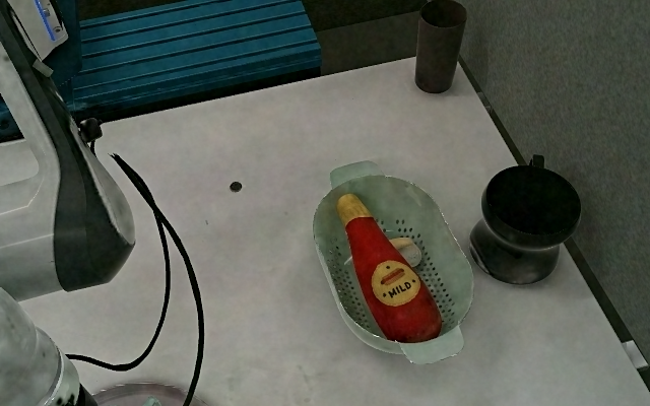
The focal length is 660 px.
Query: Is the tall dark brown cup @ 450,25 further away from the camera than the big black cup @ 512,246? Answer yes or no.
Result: yes
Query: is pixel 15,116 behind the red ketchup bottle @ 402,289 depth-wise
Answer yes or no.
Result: no
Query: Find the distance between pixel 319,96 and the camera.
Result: The depth of pixel 319,96 is 117.1 centimeters.
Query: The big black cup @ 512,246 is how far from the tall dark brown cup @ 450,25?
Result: In the real scene, the tall dark brown cup @ 450,25 and the big black cup @ 512,246 are separated by 43.6 centimeters, point to point.
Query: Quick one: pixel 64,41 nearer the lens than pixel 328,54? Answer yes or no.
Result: yes
